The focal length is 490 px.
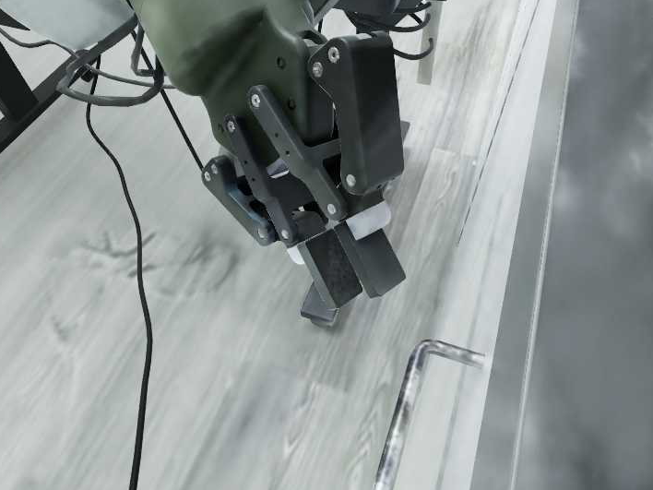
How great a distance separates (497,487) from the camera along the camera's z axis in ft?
0.313

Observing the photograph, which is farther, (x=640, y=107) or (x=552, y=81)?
(x=552, y=81)

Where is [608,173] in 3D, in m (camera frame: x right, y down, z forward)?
(0.074, -0.019, 0.129)

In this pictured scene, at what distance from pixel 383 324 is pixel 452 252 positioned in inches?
9.91

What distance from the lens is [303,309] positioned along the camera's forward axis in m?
0.979

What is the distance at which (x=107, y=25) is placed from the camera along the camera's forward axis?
0.832 ft

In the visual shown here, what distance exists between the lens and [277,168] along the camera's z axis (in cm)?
23.0

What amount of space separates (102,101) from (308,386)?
79.1cm

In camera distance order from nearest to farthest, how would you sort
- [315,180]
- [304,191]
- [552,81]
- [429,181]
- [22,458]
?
[552,81], [315,180], [304,191], [22,458], [429,181]

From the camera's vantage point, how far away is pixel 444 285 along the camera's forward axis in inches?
43.04

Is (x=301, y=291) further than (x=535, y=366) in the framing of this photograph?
Yes

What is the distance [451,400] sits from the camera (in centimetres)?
30.8

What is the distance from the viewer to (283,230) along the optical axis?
241 millimetres

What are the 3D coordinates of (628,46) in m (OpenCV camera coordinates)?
(0.099, -0.065, 0.160)

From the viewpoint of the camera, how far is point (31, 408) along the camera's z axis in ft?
3.165

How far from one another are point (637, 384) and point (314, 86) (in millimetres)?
158

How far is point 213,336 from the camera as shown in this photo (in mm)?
1041

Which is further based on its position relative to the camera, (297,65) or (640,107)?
(297,65)

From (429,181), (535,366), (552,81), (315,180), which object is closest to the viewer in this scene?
(535,366)

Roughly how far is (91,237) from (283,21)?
45.36 inches

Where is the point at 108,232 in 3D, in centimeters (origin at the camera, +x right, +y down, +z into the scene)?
(-54.2, -3.2, 121.1)

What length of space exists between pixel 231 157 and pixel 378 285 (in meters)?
0.110

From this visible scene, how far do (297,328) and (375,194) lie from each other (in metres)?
0.861
